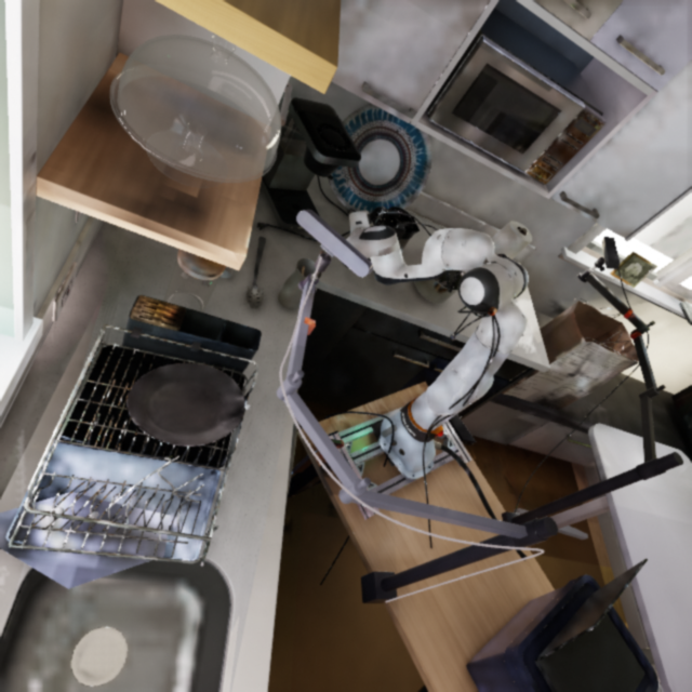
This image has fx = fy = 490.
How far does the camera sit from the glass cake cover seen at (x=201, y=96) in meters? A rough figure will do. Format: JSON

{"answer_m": 0.7}

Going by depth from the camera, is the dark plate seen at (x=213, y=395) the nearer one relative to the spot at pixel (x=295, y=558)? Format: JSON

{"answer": true}

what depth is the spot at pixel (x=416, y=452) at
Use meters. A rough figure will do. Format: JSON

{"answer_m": 1.5}

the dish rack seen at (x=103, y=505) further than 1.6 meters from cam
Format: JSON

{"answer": false}

